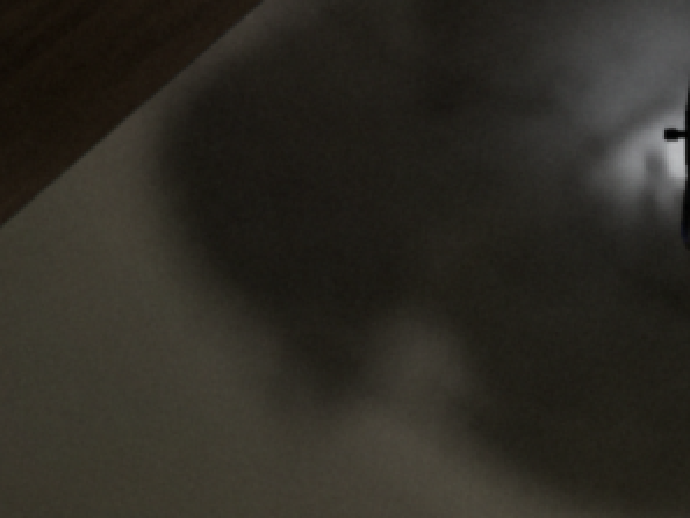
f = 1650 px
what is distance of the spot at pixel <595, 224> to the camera around 93.3 centimetres
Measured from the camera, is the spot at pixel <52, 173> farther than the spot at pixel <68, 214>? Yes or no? yes
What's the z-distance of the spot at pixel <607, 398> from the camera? around 91.1 centimetres
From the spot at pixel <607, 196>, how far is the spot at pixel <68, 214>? around 30.8 centimetres
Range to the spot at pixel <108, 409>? around 92.8 centimetres
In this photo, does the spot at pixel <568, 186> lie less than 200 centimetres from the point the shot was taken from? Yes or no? yes
